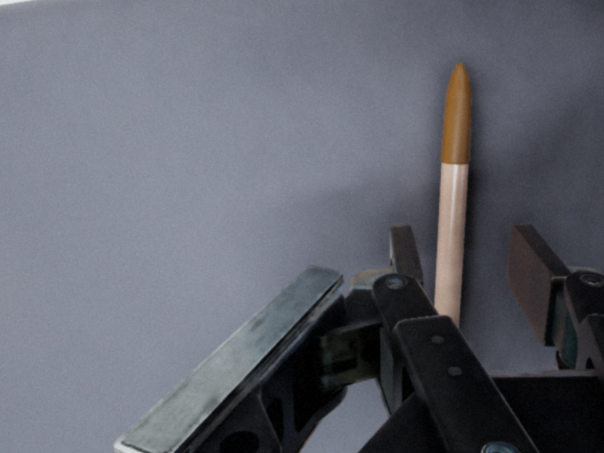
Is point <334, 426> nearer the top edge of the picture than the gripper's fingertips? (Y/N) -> N
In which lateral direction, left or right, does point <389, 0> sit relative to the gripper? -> left
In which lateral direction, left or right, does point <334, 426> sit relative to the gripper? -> left
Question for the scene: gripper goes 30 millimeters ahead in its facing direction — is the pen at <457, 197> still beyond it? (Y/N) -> N
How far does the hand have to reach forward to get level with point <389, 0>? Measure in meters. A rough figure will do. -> 0.03 meters
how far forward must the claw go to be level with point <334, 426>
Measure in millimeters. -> 11 millimeters
